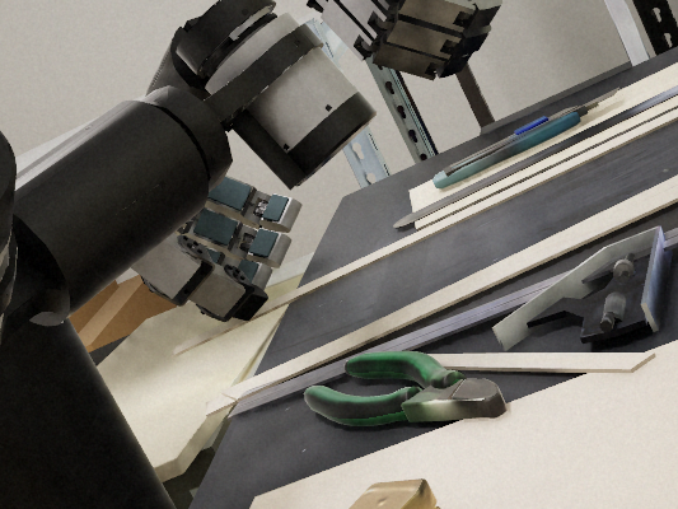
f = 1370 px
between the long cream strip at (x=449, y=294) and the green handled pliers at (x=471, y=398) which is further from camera the long cream strip
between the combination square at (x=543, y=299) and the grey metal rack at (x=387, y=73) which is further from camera the grey metal rack
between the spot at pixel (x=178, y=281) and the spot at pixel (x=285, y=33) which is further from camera the spot at pixel (x=178, y=281)
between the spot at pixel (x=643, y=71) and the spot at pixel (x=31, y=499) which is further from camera the spot at pixel (x=643, y=71)
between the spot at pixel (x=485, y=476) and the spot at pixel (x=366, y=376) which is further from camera the spot at pixel (x=366, y=376)
